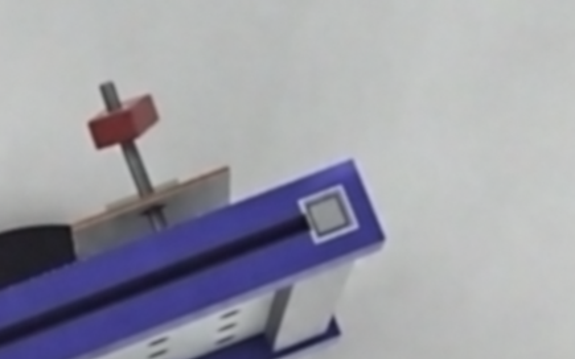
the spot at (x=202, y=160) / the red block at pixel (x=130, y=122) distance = 157 mm
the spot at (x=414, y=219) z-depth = 1043 mm
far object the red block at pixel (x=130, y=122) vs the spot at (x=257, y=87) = the spot at (x=257, y=87)
